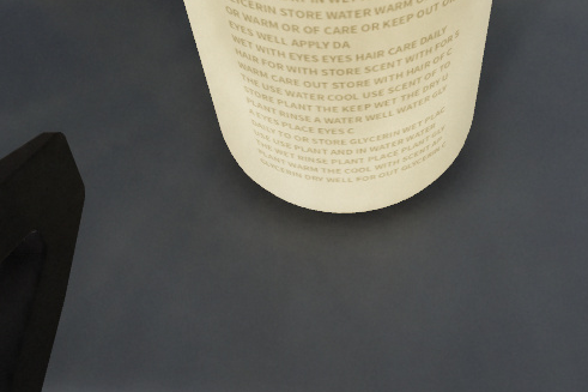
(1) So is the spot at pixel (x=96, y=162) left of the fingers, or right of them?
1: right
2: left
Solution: 2: left
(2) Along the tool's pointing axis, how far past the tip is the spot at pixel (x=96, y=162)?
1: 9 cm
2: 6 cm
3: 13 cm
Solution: 2: 6 cm
